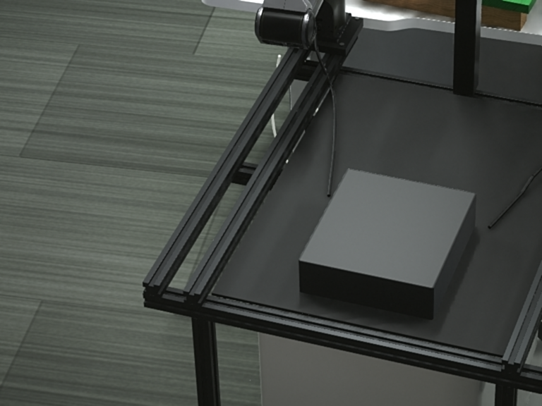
<question>Give an estimate of the distance between the spot at <108, 60> and the spot at <21, 357>. [m]</question>
<answer>Around 1.14 metres.</answer>
<question>What is the depth value of the spot at <403, 93> in m?</question>
<answer>Around 3.76 metres.</answer>
<question>What is the depth value of the spot at <463, 78> in m?</question>
<answer>Around 3.74 metres.</answer>
<question>is the spot at <47, 379> nearer to camera compared to the spot at <492, 223>
Answer yes or no.</question>
<answer>No.</answer>
<question>What is the depth value of the spot at <108, 60> in m?</question>
<answer>Around 5.21 metres.</answer>
<question>Is the spot at <481, 188> more distant from the camera than 2 metres? Answer yes or no.</question>
<answer>Yes.</answer>
<question>For this image, determine the depth of the spot at <21, 357>. [m]</question>
<answer>Around 4.32 metres.</answer>
